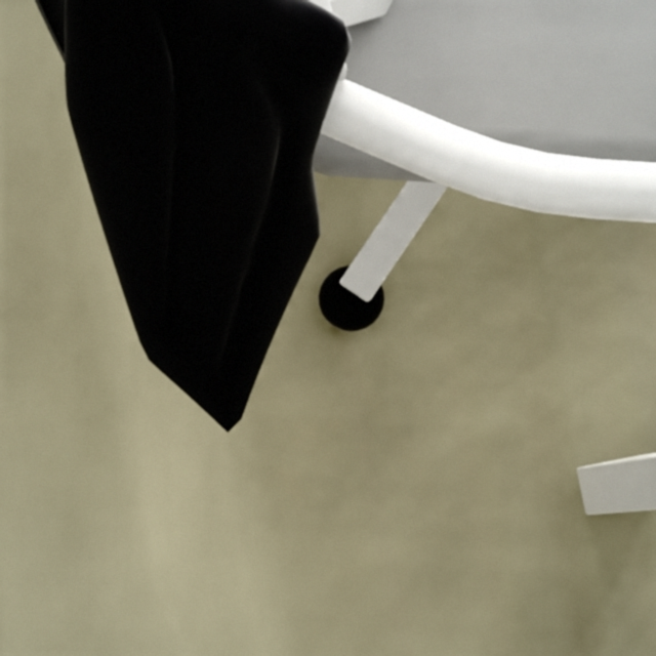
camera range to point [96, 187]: 0.88 meters.
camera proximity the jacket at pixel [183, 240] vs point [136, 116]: Point [136, 116].
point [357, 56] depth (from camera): 1.06 meters.
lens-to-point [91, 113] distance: 0.80 meters.
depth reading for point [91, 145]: 0.83 meters.
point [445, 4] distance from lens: 1.06 meters.
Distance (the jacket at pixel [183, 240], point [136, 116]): 0.15 meters.
